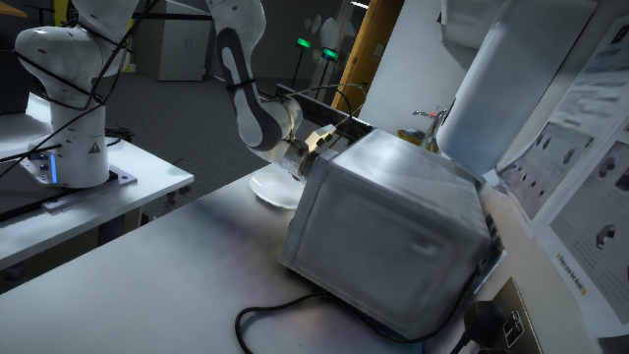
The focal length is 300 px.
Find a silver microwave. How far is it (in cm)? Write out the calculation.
Position in the image: (391, 210)
Endpoints: (304, 187), (476, 273)
Apparent size = √((476 − 304)² + (273 − 187)²) = 192 px
Physical size ≈ 29.8 cm
Distance from the camera = focal length × physical size / apparent size = 300 × 29.8 / 192 = 46.6 cm
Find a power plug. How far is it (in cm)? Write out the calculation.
Position in the image: (486, 316)
Endpoints: (479, 343), (486, 300)
Apparent size = √((486 − 479)² + (343 − 300)²) = 44 px
Physical size ≈ 5.0 cm
Distance from the camera = focal length × physical size / apparent size = 300 × 5.0 / 44 = 34.1 cm
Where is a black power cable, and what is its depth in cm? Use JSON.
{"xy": [241, 343], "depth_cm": 43.8}
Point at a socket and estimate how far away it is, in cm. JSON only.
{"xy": [527, 339], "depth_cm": 29.5}
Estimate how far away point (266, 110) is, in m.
0.643
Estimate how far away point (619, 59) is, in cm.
38.0
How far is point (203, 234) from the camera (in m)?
0.623
